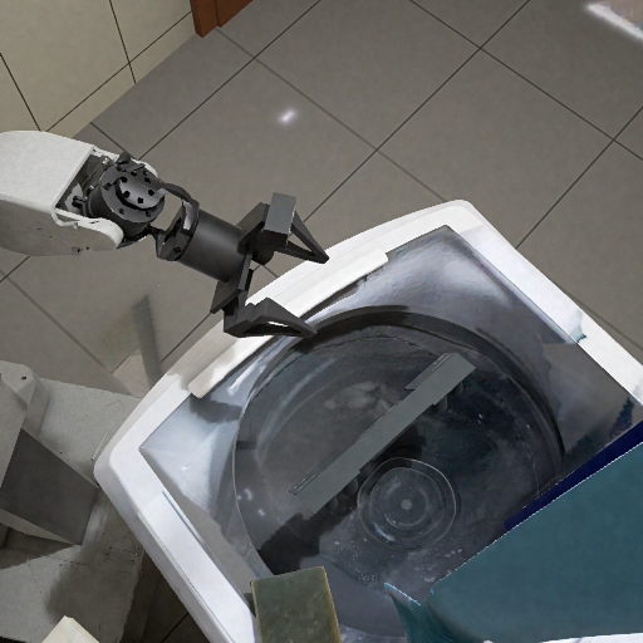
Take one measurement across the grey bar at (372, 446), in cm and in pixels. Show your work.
Physical size ≈ 24.3 cm
Endpoints: (306, 505), (468, 361)
Size in pixels = √((468 − 306)² + (505 − 361)²) = 217 px
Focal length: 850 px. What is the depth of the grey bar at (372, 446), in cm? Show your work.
Distance = focal length × physical size / size in pixels = 850 × 24.3 / 217 = 95.2 cm
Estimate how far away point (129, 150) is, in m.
2.260
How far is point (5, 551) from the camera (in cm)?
164.3
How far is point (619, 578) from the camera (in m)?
0.221
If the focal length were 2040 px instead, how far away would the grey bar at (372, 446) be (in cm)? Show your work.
Distance = focal length × physical size / size in pixels = 2040 × 24.3 / 217 = 228.4 cm
